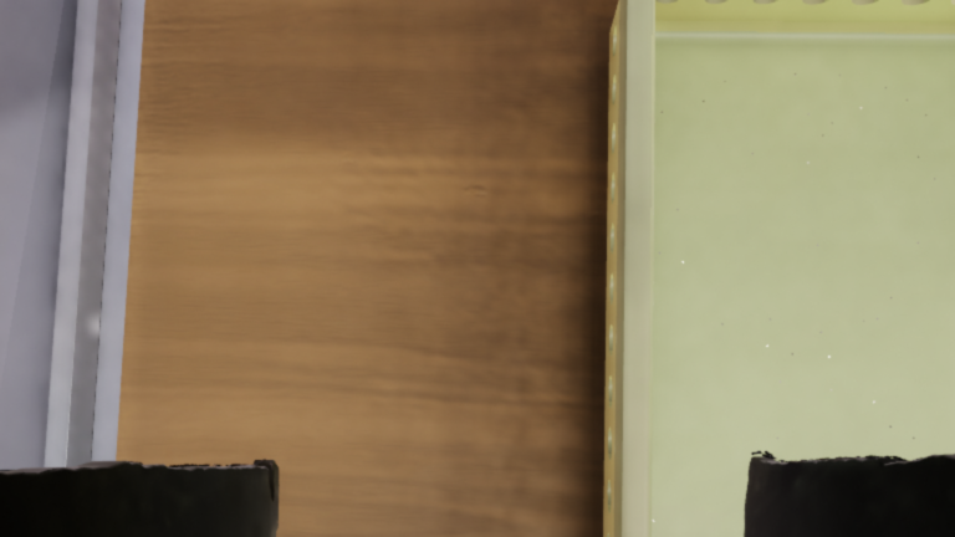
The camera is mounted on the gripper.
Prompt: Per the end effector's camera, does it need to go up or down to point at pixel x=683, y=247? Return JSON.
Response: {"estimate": "up"}

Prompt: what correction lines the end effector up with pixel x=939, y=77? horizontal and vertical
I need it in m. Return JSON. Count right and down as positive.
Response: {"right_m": 0.147, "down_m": -0.079}

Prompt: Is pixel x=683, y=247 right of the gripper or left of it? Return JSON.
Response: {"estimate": "right"}

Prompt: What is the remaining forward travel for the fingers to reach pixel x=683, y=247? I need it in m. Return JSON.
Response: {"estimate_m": 0.129}

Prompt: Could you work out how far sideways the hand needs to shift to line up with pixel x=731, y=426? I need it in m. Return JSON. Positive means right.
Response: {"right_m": 0.077}

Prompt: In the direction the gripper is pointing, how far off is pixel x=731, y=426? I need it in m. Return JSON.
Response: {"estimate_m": 0.118}

